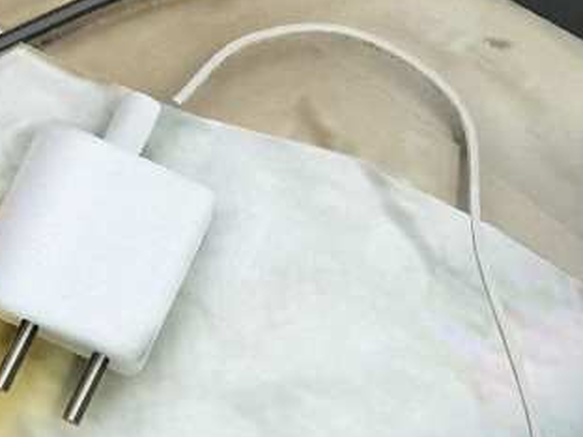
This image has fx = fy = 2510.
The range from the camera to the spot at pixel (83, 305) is 601 mm.
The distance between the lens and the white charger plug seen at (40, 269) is 602 mm.
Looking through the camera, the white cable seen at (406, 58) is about 654 mm away.
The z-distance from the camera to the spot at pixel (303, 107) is 655 mm.
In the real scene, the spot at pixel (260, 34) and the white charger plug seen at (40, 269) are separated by 91 mm, point to point.
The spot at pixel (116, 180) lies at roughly 611 mm from the camera.
